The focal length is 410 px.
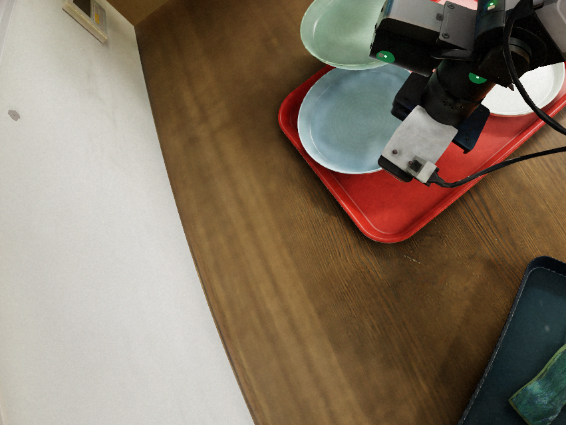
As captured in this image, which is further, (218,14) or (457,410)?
(218,14)

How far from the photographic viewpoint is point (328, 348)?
0.51 m

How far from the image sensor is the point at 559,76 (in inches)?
18.45

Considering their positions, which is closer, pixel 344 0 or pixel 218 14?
pixel 344 0

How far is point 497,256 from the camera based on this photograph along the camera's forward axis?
1.496 ft

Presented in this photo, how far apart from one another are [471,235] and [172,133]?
0.55 m

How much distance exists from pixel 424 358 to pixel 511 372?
10.7cm

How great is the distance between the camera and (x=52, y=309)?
0.33 metres

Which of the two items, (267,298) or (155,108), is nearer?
(267,298)

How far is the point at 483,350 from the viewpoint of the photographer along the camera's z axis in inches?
16.91

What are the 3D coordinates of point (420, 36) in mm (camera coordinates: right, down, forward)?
(112, -148, 309)

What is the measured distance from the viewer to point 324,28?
21.90 inches

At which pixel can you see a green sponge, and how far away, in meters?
(540, 410), 0.355 meters

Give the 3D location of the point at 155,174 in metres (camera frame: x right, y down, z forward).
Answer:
(-0.215, -0.063, 0.671)

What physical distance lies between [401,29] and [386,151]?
0.13 metres

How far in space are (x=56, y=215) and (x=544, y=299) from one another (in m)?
0.56

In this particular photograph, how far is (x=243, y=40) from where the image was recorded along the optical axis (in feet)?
2.47

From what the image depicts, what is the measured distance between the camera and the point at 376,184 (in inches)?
21.57
